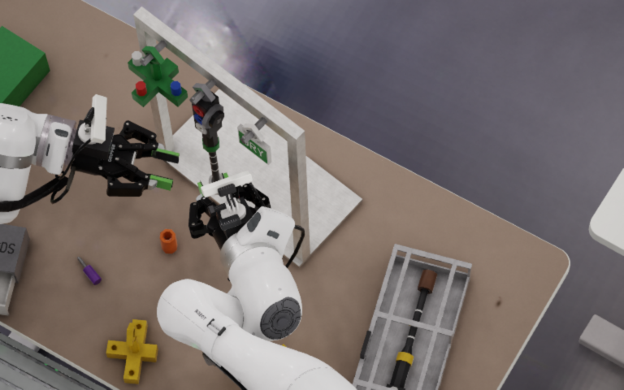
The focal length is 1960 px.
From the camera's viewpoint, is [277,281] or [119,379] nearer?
[277,281]

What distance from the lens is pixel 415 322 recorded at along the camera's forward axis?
10.735 feet

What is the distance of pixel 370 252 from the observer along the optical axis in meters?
3.406

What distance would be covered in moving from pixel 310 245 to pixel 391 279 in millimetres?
153

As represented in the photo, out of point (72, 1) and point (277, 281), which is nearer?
point (277, 281)

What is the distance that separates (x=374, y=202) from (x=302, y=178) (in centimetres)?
36.3

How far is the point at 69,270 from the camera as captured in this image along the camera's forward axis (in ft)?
11.158

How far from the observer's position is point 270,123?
300.0 centimetres

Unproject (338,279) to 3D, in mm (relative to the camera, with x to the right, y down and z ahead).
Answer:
(46, 145, 3385)

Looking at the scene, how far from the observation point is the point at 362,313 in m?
3.357

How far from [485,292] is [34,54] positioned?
2.991 feet

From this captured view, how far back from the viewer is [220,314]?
2.907 metres

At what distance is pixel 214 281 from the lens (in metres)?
3.387

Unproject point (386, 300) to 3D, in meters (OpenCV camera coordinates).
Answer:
(0.128, 0.181, 3.360)

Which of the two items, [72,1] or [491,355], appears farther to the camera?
[72,1]

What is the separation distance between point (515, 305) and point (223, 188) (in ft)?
2.046

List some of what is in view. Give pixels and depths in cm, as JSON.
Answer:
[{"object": "green holder", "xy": [157, 71], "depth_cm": 309.5}, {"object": "yellow cross-shaped block", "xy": [141, 352], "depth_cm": 331.0}, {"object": "sign", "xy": [260, 145], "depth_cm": 300.9}]

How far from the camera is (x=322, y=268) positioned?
3394mm
